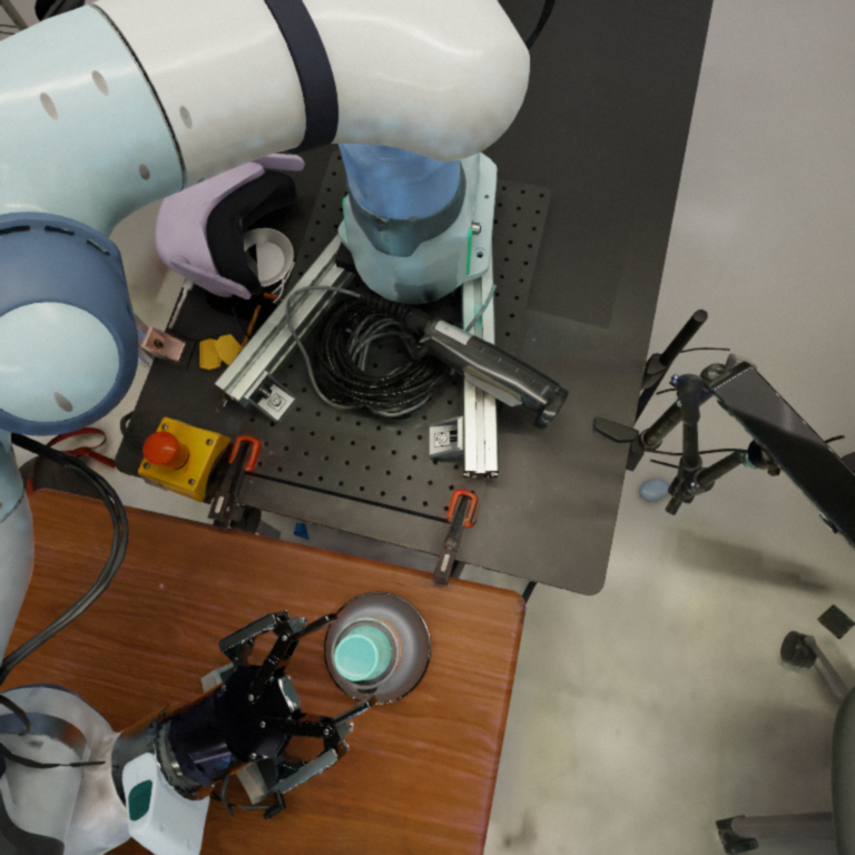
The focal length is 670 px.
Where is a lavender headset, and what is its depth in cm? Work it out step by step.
Pixel: (209, 215)
Endpoints: (156, 225), (289, 241)
Size in the image = sqrt((289 - 156)^2 + (241 - 225)^2) = 134 px
Actual size: about 16.2 cm
Depth = focal length * actual size / size in the image = 670 * 16.2 / 134 = 81.0 cm
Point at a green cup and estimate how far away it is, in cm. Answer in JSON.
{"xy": [370, 655], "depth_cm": 57.5}
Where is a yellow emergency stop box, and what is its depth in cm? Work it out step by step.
Pixel: (195, 450)
Endpoints: (172, 491), (194, 426)
Size in the image = sqrt((194 - 172)^2 + (491 - 426)^2) = 69 px
Actual size: about 7.8 cm
Depth = focal length * actual size / size in the image = 670 * 7.8 / 69 = 75.7 cm
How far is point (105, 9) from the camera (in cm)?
37.4
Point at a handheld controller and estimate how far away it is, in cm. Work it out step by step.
Pixel: (538, 389)
Endpoints: (359, 298), (558, 410)
Size in the image = sqrt((558 - 359)^2 + (410 - 298)^2) = 228 px
Actual size: about 26.7 cm
Depth = focal length * actual size / size in the image = 670 * 26.7 / 228 = 78.5 cm
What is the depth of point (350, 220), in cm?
73.9
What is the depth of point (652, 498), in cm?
152.3
